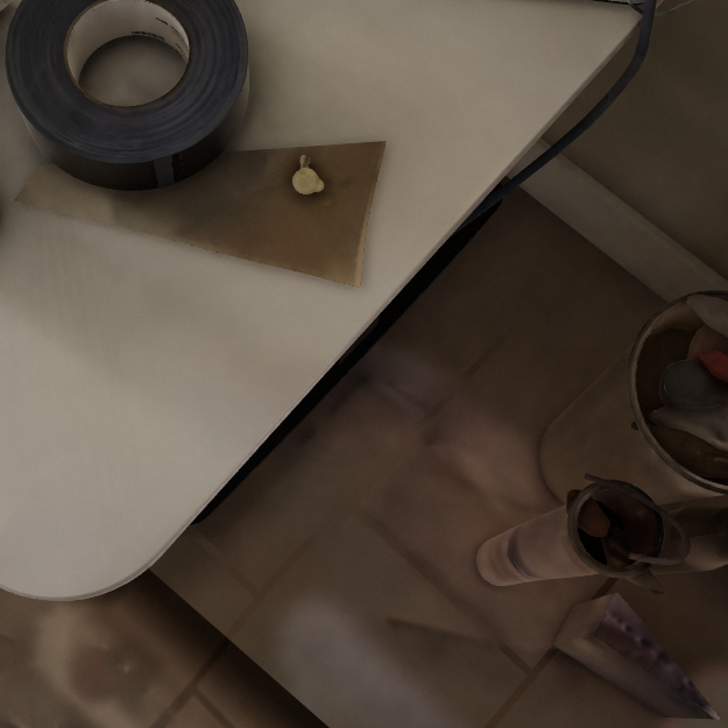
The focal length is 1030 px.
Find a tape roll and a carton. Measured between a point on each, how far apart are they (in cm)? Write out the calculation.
Tape roll: at (84, 23), depth ≈ 66.8 cm
Carton: at (668, 692), depth ≈ 119.0 cm
Difference in the image plane ≈ 85.1 cm
Depth difference = 119.0 - 66.8 = 52.2 cm
Distance = √(difference in the image plane² + depth difference²) = √(85.1² + 52.2²) = 99.8 cm
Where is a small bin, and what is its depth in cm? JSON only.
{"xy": [584, 542], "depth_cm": 95.6}
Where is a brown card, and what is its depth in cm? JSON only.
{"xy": [246, 209], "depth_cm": 67.9}
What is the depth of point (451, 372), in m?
1.426
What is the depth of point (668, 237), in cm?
136.8
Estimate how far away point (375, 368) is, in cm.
142.3
